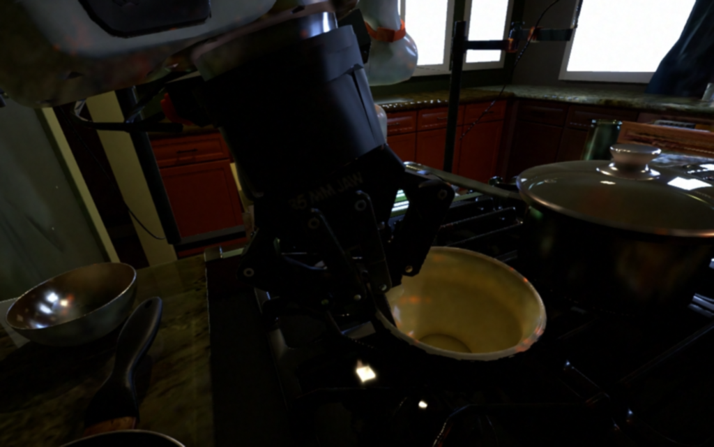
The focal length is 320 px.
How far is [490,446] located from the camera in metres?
0.259

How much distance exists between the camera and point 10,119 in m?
0.661

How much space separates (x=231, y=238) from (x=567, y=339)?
76.5 cm

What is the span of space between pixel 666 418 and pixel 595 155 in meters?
0.578

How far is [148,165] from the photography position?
708mm

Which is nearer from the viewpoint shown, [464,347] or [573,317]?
[464,347]

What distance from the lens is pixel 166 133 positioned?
5.767ft

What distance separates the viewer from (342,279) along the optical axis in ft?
0.603

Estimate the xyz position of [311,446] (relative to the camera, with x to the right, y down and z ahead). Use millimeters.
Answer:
(-34, 168, 243)

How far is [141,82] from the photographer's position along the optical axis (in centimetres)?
12.9

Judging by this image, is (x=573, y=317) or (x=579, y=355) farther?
(x=573, y=317)

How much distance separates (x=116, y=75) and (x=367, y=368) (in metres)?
0.319

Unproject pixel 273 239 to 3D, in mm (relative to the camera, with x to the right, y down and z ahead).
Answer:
(-46, 9, 177)

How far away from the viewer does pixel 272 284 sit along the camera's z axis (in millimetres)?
177

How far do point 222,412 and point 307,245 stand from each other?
22.8 centimetres

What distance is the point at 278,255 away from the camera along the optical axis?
187 millimetres

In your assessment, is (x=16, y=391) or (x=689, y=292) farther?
(x=16, y=391)
